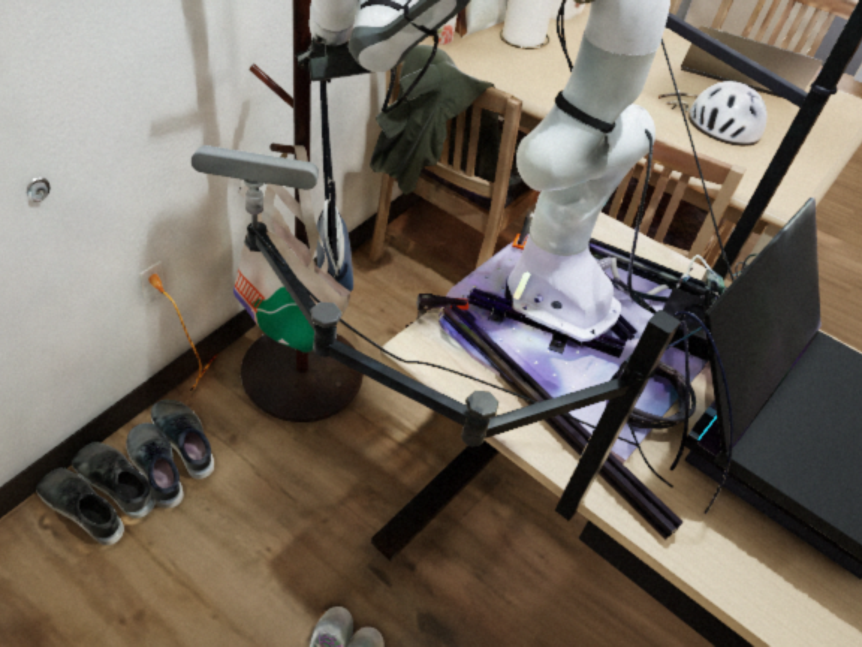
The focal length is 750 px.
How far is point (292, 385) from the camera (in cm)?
237.9
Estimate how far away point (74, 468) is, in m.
2.15
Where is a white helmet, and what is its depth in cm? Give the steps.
Pixel: (729, 117)
Endpoints: (719, 141), (739, 82)
Size in pixels = √((739 − 719)² + (141 − 82)²) = 62 px
Real size ≈ 16.5 cm
Depth = focal length × real size / size in pixels = 750 × 16.5 / 62 = 199.6 cm
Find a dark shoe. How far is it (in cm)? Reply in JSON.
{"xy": [133, 490], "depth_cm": 209.8}
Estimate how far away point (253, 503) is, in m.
2.11
